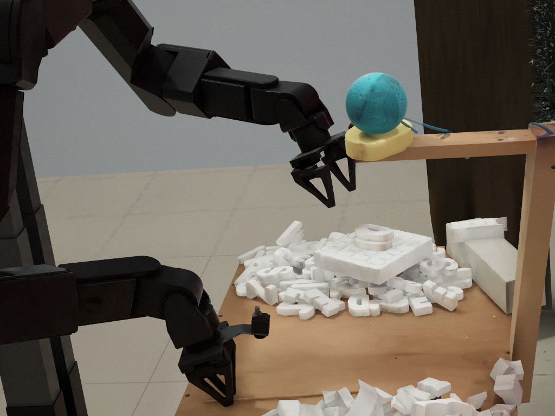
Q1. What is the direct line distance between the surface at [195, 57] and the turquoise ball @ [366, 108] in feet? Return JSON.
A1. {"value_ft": 2.0}

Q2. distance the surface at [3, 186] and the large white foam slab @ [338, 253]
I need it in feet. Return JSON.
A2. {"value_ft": 2.2}

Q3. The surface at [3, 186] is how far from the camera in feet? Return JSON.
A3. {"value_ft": 5.0}

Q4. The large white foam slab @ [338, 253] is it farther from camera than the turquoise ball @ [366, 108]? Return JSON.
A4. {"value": true}

